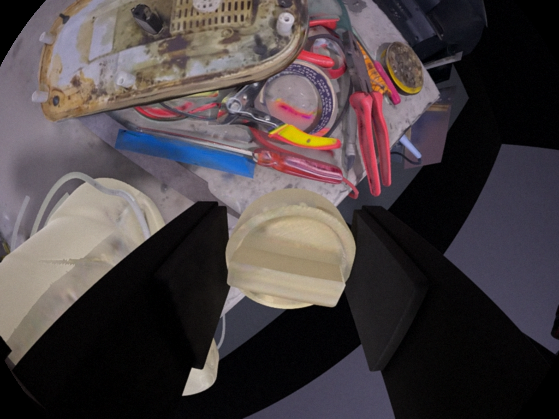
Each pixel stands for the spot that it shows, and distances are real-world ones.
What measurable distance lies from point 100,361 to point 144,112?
26.9 centimetres

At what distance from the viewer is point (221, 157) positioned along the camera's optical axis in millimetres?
240

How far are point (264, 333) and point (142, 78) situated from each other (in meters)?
1.749

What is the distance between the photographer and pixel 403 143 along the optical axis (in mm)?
369

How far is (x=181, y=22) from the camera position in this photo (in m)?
0.147

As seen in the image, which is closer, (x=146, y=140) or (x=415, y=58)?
(x=146, y=140)

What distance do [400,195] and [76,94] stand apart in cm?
182.4

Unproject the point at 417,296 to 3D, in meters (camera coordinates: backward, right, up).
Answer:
(-0.028, 0.022, -0.014)

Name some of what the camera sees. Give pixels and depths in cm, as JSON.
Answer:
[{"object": "clear tape roll", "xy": [323, 90], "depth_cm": 24.1}, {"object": "blue strip", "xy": [162, 151], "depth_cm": 21.8}, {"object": "red handled pliers", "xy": [363, 104], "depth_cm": 22.9}, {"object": "cream knob", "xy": [285, 265], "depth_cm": 5.7}, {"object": "long grey rod", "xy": [352, 138], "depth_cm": 26.3}]

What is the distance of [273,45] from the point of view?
170 mm

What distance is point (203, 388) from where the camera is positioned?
255 mm

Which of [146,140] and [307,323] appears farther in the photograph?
[307,323]

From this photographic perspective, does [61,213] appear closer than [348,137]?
Yes

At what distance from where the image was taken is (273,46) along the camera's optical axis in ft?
0.561

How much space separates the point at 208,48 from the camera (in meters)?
0.164

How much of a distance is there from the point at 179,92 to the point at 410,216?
188.0cm

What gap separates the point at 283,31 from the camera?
0.540 ft

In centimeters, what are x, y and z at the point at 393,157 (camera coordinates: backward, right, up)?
(-117.6, 69.8, 31.6)
